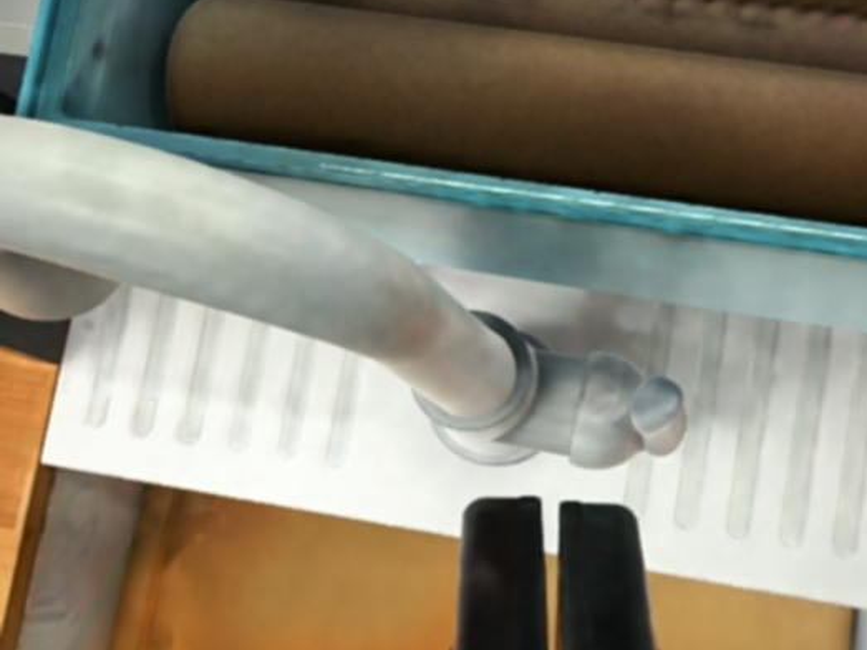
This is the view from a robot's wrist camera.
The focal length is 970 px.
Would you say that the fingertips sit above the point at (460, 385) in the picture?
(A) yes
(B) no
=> (B)
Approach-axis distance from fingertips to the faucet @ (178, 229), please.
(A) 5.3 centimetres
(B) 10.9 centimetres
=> (A)
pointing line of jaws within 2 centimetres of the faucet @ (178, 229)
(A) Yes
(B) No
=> (B)
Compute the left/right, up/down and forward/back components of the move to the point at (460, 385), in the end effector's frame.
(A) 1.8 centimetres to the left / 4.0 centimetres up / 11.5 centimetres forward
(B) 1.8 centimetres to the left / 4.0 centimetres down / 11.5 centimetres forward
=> (B)
